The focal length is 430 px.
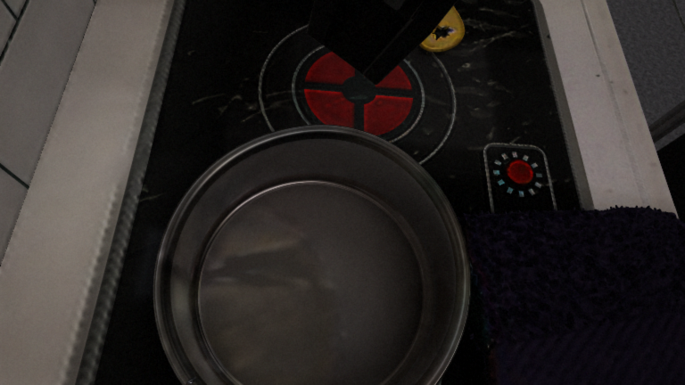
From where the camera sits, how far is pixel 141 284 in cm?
15.1

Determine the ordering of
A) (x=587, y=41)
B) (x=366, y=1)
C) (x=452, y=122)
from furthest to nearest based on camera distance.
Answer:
(x=587, y=41) > (x=452, y=122) > (x=366, y=1)

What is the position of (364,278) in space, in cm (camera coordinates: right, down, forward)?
(0.8, 3.2, 16.0)

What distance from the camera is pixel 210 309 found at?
0.149 m

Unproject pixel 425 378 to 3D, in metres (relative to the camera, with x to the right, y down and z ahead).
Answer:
(0.024, 0.053, 0.122)

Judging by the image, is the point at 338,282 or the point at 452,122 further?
the point at 452,122

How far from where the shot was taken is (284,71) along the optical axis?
198 mm

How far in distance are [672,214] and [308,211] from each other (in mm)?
149

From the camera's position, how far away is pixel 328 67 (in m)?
0.202

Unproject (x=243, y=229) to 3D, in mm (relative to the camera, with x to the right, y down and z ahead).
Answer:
(-38, 14, 162)

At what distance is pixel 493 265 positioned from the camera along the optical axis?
0.152 metres

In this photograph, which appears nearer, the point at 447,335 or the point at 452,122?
the point at 447,335

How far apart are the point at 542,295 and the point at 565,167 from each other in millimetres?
70

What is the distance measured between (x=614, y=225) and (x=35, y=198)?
0.224 metres

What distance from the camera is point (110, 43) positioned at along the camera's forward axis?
19.9 cm

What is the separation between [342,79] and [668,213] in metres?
0.149

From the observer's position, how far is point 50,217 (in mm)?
162

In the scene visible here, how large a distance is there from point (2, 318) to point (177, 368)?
0.078 metres

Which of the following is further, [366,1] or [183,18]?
[183,18]

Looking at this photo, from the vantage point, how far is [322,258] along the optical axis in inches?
6.36

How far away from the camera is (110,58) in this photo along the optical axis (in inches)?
7.68

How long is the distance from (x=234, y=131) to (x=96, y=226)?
64 mm

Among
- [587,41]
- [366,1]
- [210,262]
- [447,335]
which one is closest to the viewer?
[366,1]
